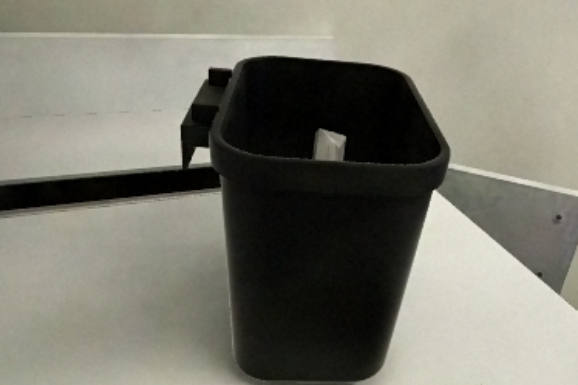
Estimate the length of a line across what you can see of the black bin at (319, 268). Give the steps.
Physical span: about 23.7 cm
Opposite edges: (316, 58), (316, 381)
Apparent span = 381 - 58 = 323 px
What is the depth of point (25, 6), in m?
0.633
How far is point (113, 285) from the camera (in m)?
0.424
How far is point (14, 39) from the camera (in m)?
0.628
